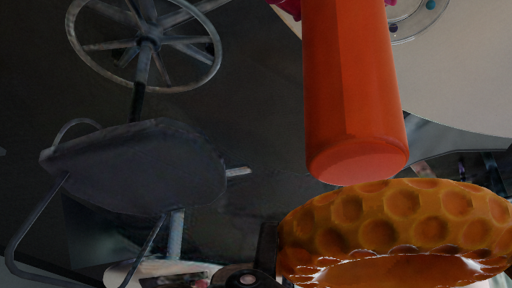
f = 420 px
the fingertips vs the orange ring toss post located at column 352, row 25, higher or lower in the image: Lower.
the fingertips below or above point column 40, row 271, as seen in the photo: Above.
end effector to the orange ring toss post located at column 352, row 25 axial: 2.8 cm.
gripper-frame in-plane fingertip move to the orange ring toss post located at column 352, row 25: Left by 1.2 cm, up by 7.5 cm.
